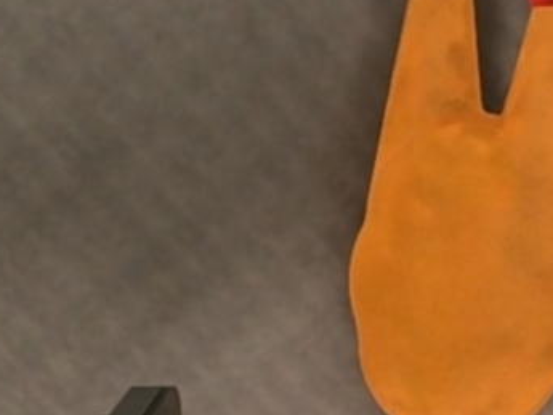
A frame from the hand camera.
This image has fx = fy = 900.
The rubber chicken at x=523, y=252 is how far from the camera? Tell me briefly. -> 14.9 centimeters or so.
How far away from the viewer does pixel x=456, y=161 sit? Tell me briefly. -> Roughly 15.3 centimeters from the viewpoint.
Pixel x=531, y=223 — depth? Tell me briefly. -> Roughly 14.9 centimeters.
